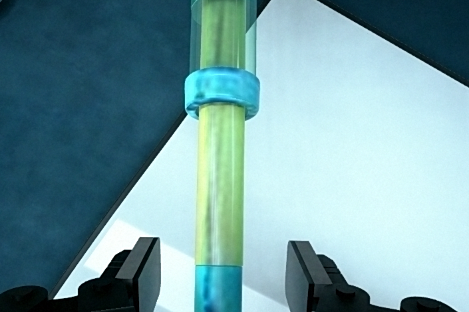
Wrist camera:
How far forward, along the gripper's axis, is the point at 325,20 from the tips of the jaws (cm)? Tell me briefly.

15.4 centimeters from the fingertips.

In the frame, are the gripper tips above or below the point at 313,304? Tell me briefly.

The gripper tips appear above the point at 313,304 in the frame.

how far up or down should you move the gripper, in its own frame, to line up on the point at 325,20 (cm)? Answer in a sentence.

The gripper's vertical error to the point at 325,20, expressed in its own frame, is 10.2 centimeters up.

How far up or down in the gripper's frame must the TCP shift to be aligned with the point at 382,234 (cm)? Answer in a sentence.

In the gripper's own frame, the vertical correction needed to align with the point at 382,234 is 2.1 centimeters down.

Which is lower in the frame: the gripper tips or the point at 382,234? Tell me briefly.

In the frame, the gripper tips appear lower than the point at 382,234.

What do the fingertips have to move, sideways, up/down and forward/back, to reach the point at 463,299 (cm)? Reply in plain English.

13.5 centimeters to the right, 5.4 centimeters down and 8.3 centimeters forward, gripper frame.

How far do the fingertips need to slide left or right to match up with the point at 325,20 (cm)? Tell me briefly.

6.3 centimeters to the right or so.

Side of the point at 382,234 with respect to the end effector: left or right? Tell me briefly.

Right, as far as I can tell.

